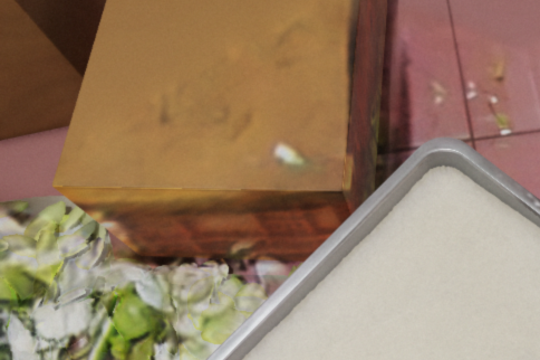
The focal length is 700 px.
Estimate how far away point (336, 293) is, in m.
0.640
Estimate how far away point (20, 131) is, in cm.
111.8
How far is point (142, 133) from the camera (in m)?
0.805
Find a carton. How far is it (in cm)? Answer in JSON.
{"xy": [208, 123], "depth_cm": 80.0}
